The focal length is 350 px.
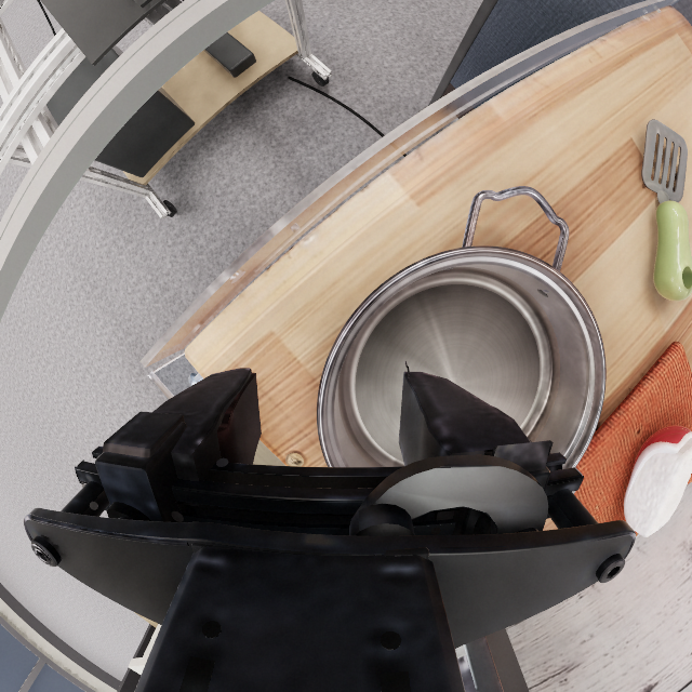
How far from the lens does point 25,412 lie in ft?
2.627

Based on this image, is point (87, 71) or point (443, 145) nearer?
point (443, 145)

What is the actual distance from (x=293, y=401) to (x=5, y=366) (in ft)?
4.263

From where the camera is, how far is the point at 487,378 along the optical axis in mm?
126

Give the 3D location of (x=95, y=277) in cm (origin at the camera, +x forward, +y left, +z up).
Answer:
(70.7, 63.6, 17.4)

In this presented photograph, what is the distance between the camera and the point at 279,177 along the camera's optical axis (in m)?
0.662

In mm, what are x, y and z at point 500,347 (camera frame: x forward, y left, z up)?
(123, -59, -1)

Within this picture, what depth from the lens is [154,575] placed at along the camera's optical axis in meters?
0.035

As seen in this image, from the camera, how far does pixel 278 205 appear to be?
0.675 meters

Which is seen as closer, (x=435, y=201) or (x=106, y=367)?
(x=435, y=201)

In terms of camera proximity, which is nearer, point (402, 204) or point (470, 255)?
point (470, 255)

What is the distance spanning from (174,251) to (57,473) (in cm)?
91.1

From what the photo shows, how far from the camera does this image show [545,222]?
11.4 cm

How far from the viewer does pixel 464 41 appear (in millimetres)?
343

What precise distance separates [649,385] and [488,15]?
46.1 cm

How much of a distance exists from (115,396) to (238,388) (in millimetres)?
922

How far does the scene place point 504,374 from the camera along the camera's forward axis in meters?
0.125

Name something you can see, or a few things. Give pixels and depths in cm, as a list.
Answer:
- spatula [674, 275]: 9.9 cm
